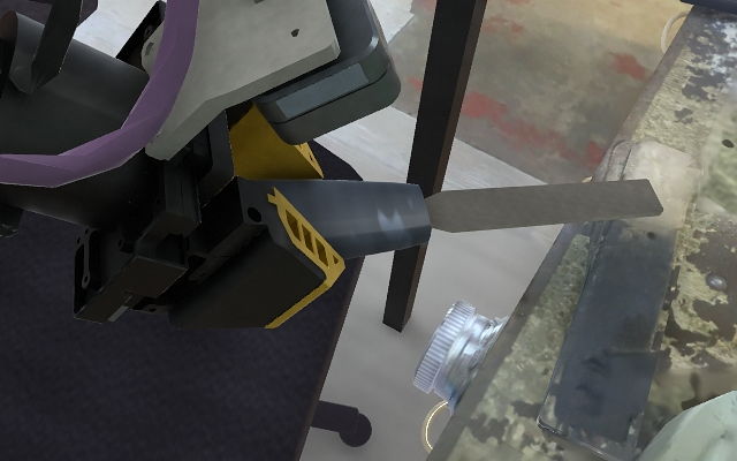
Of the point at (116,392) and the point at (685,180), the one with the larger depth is the point at (116,392).
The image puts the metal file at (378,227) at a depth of 11 in.
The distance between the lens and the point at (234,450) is 27 in.
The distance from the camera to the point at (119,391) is 28 in.
